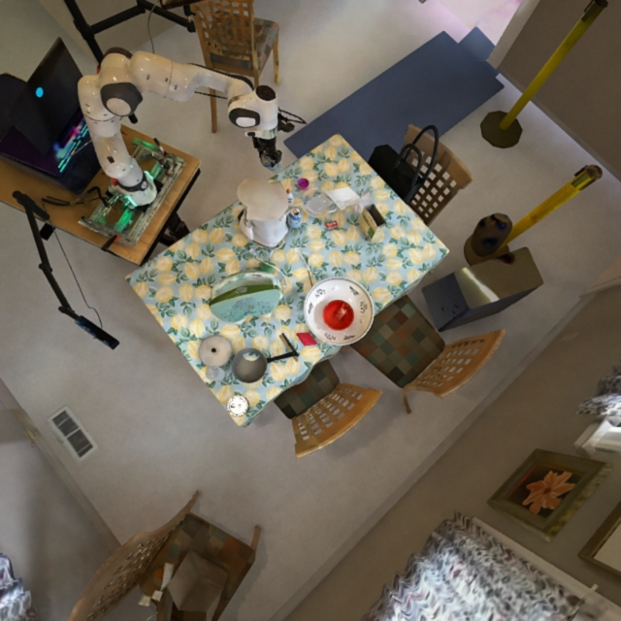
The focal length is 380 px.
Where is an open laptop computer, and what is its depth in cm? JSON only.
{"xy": [36, 131], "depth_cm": 150.4}
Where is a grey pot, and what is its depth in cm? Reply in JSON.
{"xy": [248, 371], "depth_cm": 174.5}
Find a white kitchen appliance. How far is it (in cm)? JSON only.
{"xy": [251, 196], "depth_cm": 161.2}
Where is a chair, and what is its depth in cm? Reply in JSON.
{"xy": [462, 177], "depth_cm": 187.4}
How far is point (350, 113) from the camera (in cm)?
299.5
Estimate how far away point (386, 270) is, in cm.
190.7
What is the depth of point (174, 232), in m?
2.032
